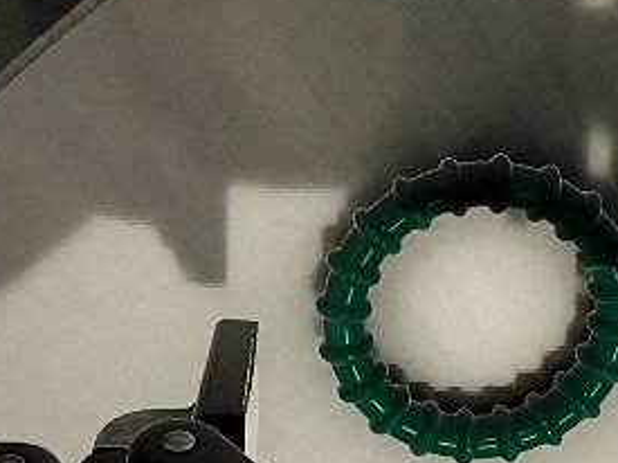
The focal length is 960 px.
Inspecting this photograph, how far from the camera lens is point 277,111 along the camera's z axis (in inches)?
7.12

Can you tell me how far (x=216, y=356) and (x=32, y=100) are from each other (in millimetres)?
71

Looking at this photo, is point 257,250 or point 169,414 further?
point 257,250

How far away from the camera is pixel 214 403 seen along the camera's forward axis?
0.125 meters

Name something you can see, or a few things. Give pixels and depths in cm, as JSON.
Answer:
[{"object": "dark green ring", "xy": [387, 410], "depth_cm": 18.8}]

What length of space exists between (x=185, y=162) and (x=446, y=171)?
50 millimetres

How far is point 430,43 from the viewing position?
0.177m

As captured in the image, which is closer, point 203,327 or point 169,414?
point 169,414

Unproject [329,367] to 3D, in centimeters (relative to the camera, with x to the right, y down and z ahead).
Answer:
(0.4, 2.8, 19.7)

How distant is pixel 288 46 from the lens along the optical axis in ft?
0.581

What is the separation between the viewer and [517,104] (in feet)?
0.590

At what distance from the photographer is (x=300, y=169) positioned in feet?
0.605

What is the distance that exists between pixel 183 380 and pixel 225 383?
70 mm

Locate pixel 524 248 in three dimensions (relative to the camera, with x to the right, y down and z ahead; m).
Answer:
(0.043, 0.003, 0.189)

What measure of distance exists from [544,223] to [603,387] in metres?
0.034

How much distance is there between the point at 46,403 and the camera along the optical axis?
0.657 ft

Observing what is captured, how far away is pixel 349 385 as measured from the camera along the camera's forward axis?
7.36 inches
